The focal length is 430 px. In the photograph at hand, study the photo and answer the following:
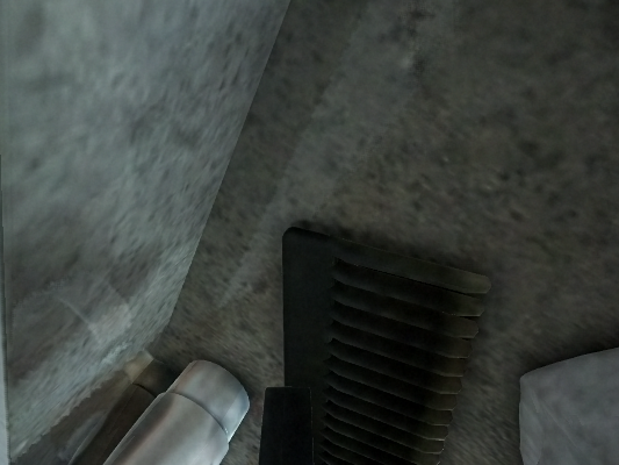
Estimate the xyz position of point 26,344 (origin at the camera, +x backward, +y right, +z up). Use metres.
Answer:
(-0.094, -0.063, -0.025)

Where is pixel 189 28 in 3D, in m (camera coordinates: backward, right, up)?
(-0.078, -0.022, 0.037)

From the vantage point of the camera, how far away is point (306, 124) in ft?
0.405

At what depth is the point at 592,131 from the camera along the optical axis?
0.098 meters

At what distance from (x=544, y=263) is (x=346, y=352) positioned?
68mm

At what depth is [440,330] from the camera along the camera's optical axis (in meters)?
0.128

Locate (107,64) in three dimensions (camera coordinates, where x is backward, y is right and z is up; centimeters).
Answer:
(-6.5, -3.1, 2.6)

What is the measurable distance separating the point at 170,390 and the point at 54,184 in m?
0.137

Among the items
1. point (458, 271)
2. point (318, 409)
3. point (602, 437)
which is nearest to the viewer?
point (602, 437)

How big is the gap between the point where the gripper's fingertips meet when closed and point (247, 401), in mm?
83

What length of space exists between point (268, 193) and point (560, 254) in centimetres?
8.4

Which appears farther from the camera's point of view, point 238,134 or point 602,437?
point 238,134

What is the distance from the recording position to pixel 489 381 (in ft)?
0.460

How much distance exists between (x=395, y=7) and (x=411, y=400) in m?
0.119

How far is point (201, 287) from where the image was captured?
17.4cm

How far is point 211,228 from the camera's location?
0.157 meters

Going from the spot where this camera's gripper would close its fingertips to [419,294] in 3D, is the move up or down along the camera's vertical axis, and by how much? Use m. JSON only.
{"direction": "up", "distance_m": 0.029}

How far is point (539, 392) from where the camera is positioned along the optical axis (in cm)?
12.0

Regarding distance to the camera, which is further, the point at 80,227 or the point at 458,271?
the point at 458,271

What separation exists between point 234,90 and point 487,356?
10.9 cm

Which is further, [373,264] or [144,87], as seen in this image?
[373,264]

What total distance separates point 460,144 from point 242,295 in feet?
0.321

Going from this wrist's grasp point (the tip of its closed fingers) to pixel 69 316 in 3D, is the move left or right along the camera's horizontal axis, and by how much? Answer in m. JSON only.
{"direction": "left", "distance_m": 0.053}

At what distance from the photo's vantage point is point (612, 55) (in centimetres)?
9.0

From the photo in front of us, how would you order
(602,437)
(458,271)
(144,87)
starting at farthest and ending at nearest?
1. (458,271)
2. (602,437)
3. (144,87)

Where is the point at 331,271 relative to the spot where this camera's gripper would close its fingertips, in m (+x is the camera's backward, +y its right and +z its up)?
(-0.020, 0.013, 0.035)

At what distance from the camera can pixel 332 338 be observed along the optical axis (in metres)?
0.153
